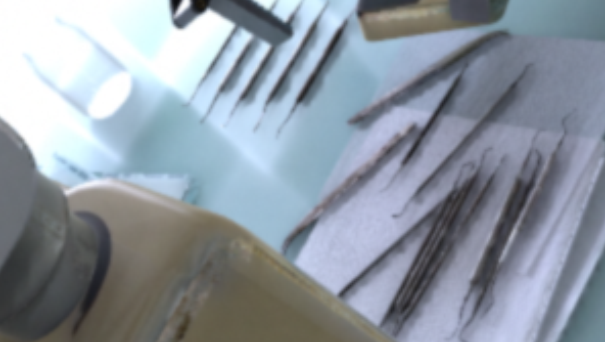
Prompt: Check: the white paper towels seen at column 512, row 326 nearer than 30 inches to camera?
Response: yes

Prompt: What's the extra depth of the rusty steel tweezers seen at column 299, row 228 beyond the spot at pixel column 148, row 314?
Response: 18.8 inches

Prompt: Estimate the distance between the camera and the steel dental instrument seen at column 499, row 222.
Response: 25.1 inches

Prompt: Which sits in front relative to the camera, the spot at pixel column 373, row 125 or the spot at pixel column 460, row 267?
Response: the spot at pixel column 460, row 267

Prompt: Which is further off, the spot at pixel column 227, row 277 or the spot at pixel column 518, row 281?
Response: the spot at pixel column 518, row 281

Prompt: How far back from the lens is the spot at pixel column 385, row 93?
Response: 30.9 inches

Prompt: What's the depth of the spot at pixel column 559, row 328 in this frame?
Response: 22.7 inches

